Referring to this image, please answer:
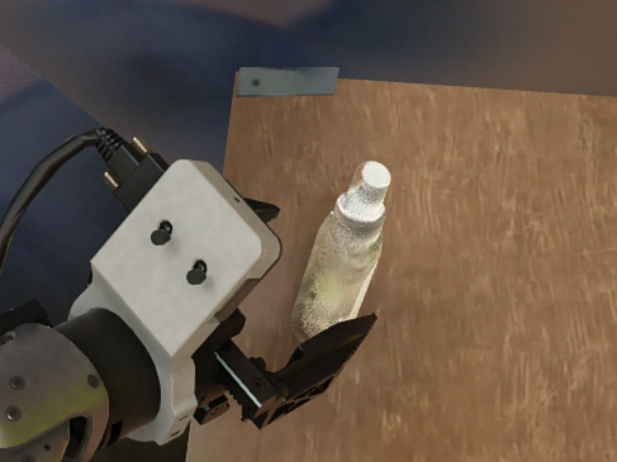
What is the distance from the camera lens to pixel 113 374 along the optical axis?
1.912 ft

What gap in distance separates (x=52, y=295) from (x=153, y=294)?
241mm

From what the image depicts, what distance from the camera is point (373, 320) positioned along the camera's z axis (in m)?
0.67

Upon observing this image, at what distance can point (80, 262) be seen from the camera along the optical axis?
763 millimetres

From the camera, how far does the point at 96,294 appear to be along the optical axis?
23.80 inches

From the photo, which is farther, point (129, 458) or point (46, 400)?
point (129, 458)

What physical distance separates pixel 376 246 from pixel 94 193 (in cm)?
13.7

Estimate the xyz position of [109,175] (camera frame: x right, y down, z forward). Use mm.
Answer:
(-74, -21, 598)

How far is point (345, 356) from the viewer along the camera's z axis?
646mm

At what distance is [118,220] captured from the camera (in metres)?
0.74

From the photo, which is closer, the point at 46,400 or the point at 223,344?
the point at 46,400

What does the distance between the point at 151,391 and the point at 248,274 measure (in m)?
0.07

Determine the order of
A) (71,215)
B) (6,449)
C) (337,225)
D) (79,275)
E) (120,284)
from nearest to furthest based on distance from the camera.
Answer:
(6,449) < (120,284) < (337,225) < (71,215) < (79,275)

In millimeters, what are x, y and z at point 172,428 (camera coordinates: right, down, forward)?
(-51, 74, 603)

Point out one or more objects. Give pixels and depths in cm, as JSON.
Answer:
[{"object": "translucent bottle", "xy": [331, 260], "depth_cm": 67.0}]

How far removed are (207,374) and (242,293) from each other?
0.04 metres

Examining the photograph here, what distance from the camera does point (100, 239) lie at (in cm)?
73.6

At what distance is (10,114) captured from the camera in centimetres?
66.5
